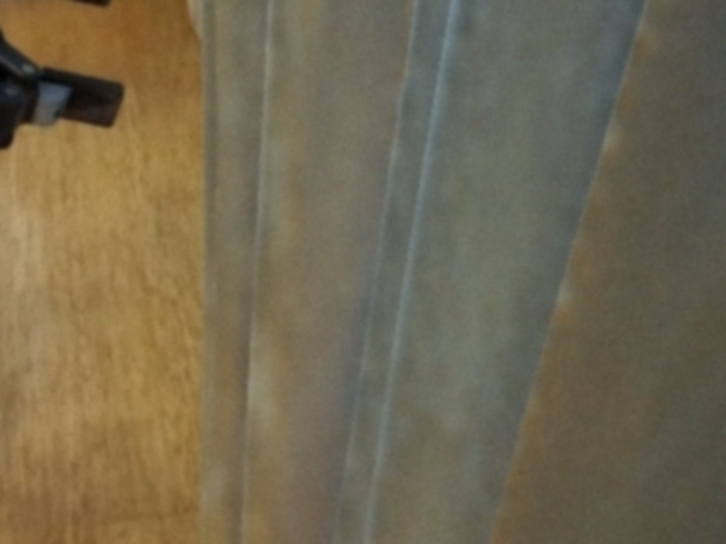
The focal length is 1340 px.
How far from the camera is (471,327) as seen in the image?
0.385 meters

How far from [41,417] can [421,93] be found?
1.462 metres

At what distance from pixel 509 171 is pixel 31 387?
1610mm

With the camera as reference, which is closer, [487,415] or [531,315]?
[531,315]

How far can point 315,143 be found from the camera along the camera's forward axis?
633mm

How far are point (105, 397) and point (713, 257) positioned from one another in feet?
5.387

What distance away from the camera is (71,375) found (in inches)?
73.89

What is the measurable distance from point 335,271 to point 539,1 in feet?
1.313

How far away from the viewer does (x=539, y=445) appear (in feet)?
1.096

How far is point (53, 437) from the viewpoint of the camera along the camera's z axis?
1.803 meters

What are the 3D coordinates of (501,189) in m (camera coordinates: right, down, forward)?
(0.035, -0.021, 0.345)

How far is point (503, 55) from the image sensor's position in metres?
0.320

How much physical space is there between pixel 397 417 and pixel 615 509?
0.364ft

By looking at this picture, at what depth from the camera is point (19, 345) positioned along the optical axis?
1907 mm

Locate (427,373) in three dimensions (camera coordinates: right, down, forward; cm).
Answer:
(1.9, 3.0, 41.4)

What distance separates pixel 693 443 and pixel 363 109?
12.62 inches

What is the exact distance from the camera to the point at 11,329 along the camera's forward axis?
75.83 inches

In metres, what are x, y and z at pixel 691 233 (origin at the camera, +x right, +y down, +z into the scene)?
(0.065, -0.008, 0.277)

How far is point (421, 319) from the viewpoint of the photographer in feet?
1.320
